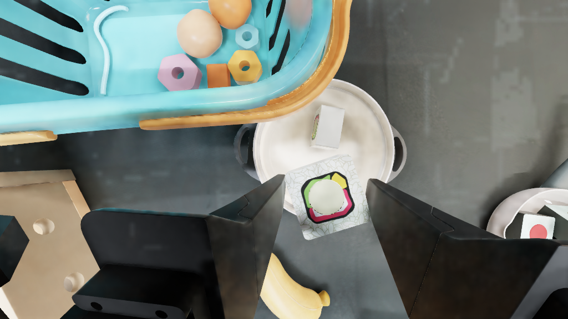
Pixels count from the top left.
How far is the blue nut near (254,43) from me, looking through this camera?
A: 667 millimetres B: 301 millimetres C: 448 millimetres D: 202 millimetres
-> D: 202 millimetres
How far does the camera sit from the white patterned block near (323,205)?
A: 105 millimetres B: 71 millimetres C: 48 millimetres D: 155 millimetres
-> A: 105 millimetres
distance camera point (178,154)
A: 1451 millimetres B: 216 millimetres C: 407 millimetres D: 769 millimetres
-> B: 216 millimetres
